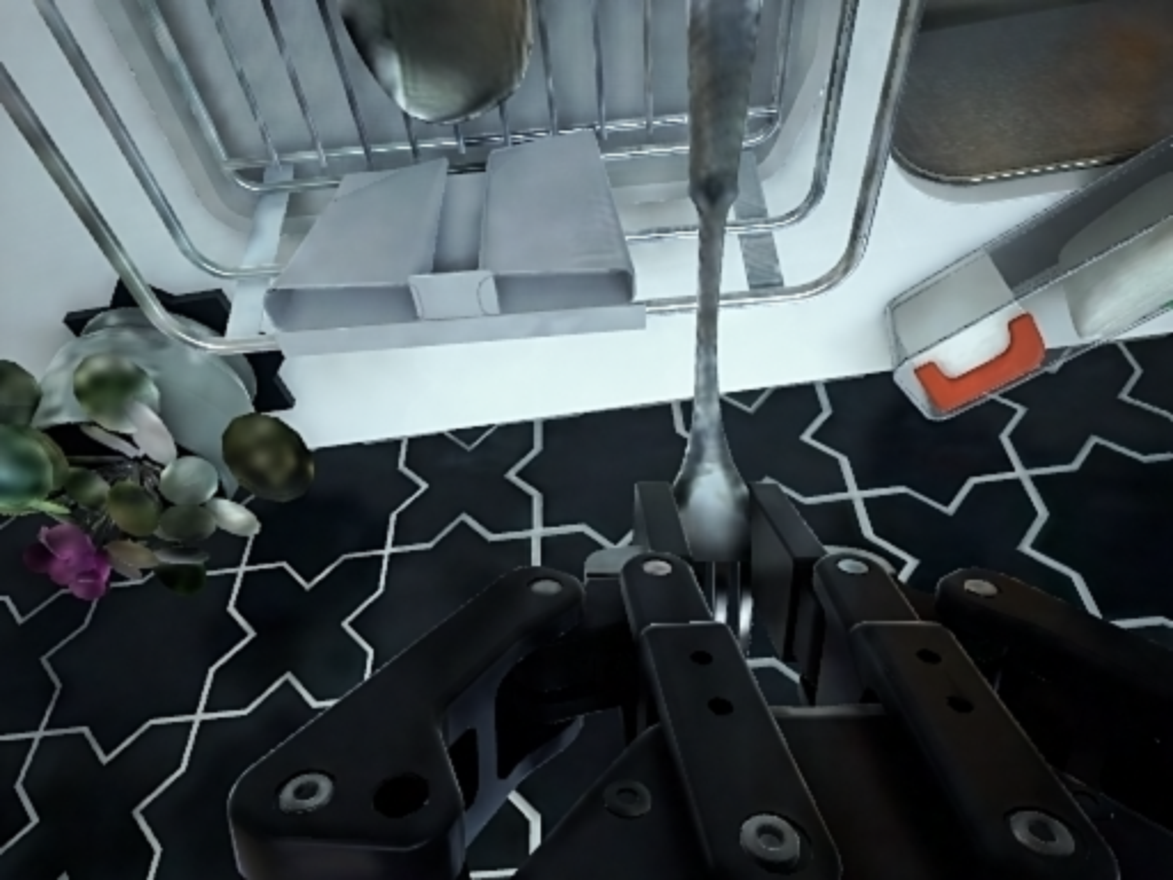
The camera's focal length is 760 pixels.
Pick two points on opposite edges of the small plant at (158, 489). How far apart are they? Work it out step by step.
Physical size ≈ 17.1 cm
Edges: (83, 330), (203, 583)
Size in the image = sqrt((203 - 83)^2 + (583 - 330)^2) = 280 px
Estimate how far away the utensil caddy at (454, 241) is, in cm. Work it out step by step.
Physical size ≈ 14.9 cm
Edges: (293, 254), (623, 228)
Size in the image = sqrt((623 - 293)^2 + (254 - 228)^2) = 331 px
Distance = focal length * physical size / size in the image = 760 * 14.9 / 331 = 34.2 cm
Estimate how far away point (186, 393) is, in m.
0.443
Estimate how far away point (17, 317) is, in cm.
49.4
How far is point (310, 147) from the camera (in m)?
0.410
